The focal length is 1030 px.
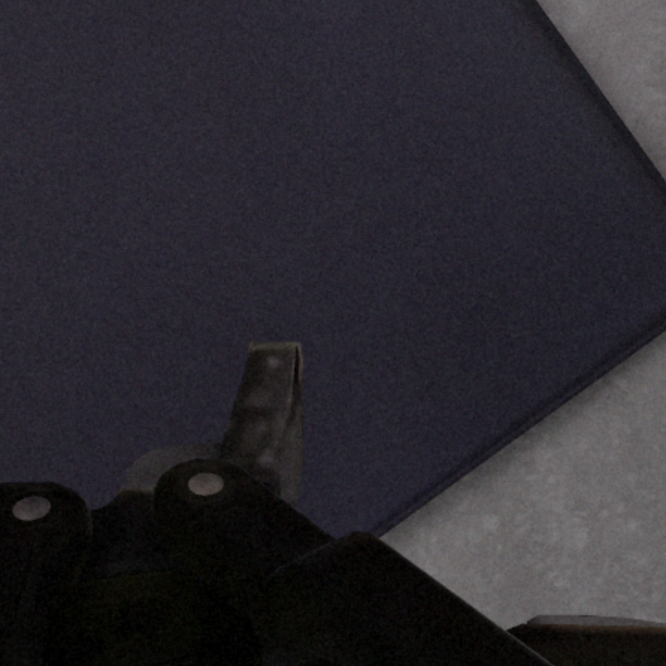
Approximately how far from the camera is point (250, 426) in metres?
0.13

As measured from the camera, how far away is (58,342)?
0.27 m

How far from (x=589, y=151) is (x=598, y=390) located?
2.59 inches

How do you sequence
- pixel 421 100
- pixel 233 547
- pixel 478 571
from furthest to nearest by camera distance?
1. pixel 478 571
2. pixel 421 100
3. pixel 233 547

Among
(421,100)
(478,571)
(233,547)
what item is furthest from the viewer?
(478,571)

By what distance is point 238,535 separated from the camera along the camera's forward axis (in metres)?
0.11

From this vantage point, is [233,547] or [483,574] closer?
[233,547]

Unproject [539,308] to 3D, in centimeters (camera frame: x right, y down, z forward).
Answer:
(5.3, -0.6, 26.5)

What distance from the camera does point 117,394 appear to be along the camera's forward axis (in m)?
0.27

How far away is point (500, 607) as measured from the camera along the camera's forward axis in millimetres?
306

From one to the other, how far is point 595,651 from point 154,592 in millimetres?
47

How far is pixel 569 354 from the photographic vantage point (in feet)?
0.88

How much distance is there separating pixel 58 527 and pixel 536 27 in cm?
18.5

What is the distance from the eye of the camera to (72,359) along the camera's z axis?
0.27 m

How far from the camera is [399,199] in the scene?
258 mm

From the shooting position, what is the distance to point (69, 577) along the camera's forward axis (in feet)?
0.34

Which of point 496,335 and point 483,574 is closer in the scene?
point 496,335

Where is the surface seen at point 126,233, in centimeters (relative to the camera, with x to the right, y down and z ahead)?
(-5.2, -2.5, 26.0)

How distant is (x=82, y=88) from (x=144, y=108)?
15mm

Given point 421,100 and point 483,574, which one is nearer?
point 421,100

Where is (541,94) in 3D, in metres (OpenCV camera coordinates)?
(0.050, -0.057, 0.251)
